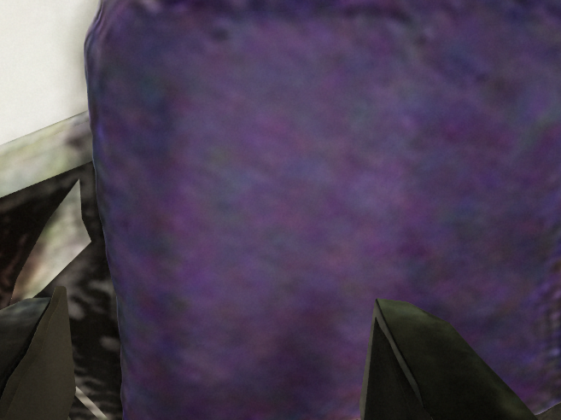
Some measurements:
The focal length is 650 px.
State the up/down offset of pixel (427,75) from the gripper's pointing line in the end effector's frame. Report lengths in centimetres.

4.4 cm up

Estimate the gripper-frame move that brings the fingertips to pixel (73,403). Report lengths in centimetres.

3.3 cm left, 2.8 cm down, 2.1 cm forward

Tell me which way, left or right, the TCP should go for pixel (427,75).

right

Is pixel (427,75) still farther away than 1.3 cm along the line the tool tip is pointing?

yes

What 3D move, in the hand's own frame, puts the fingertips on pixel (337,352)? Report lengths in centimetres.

2.5 cm right, 1.4 cm down, 2.1 cm forward

